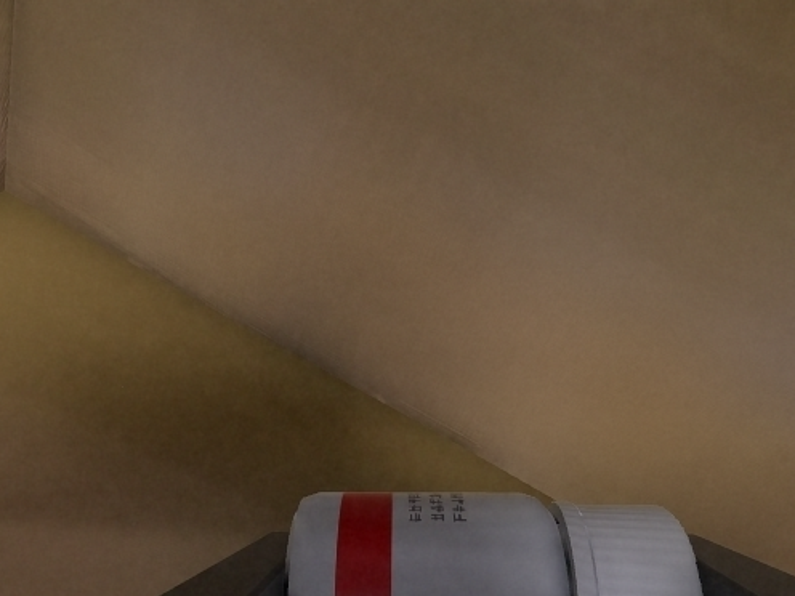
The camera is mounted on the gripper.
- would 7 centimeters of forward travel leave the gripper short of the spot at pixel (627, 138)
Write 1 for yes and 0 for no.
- 0
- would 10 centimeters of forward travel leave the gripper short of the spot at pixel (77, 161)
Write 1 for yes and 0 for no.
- 0
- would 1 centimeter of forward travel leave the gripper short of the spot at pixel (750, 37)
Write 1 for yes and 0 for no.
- 1
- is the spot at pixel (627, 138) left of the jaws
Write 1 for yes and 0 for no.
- 0
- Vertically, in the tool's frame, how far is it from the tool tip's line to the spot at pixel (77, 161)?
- Up 5.4 centimeters.
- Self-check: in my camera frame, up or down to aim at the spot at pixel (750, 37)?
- Up.
